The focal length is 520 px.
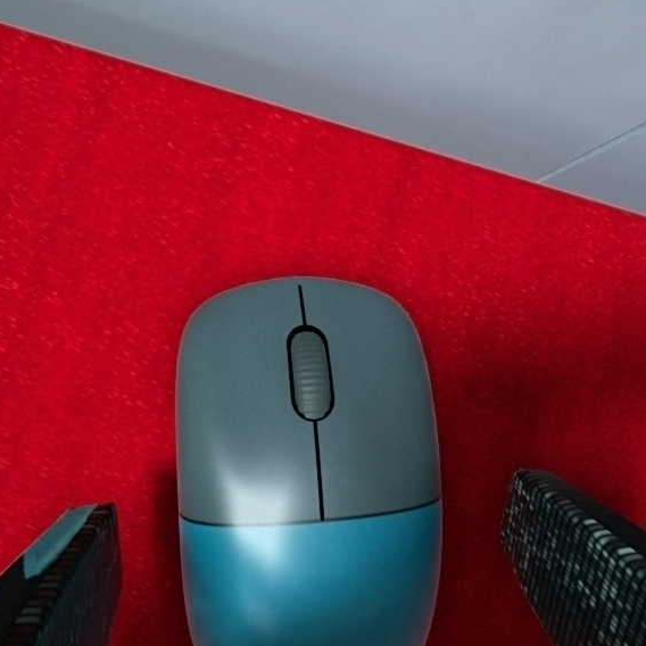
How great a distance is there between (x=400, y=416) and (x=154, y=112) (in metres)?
0.098

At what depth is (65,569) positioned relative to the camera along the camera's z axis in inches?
3.05

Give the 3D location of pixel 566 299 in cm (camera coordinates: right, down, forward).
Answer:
(6.9, -0.7, 14.9)

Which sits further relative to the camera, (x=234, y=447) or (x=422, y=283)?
(x=422, y=283)

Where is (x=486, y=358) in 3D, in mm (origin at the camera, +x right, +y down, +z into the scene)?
(45, 10, 145)

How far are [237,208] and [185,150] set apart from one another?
20 mm

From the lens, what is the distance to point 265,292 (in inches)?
4.72

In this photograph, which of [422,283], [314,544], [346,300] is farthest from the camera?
[422,283]

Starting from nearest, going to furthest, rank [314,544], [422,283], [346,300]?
[314,544], [346,300], [422,283]

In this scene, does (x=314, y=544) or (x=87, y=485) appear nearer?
(x=314, y=544)

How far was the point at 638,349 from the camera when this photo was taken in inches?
6.00

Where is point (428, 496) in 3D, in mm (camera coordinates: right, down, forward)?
(21, 35, 106)

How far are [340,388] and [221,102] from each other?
0.082 metres

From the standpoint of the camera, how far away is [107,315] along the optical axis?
0.130m

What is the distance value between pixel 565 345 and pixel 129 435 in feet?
0.395

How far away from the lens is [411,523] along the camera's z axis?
10.3 cm

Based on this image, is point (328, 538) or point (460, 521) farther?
point (460, 521)

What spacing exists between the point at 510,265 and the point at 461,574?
0.085 meters

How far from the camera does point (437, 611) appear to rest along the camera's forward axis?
0.465ft

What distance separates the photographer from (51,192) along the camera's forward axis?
129 mm

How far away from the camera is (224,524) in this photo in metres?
0.098

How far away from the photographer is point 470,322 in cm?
14.5

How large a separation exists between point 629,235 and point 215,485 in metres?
0.133
